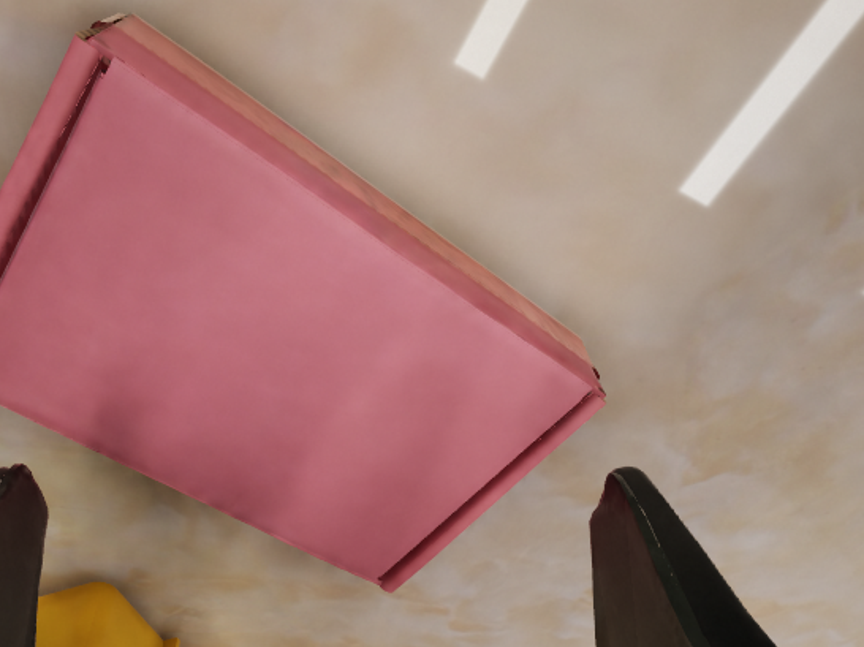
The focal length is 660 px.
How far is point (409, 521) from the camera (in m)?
0.17
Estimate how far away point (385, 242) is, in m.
0.13
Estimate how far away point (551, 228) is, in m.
0.15
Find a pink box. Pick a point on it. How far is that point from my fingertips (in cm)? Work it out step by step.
Where the fingertips would meet: at (314, 532), depth ≈ 10.7 cm
Pink box: at (241, 375), depth ≈ 14.3 cm
Forward = object depth − fingertip depth = 14.3 − 10.7 = 3.6 cm
Right of the fingertips ≈ -1.7 cm
Down from the fingertips ≈ -2.5 cm
Distance = √(forward² + right² + down²) = √(3.6² + (-1.7)² + (-2.5)²) = 4.7 cm
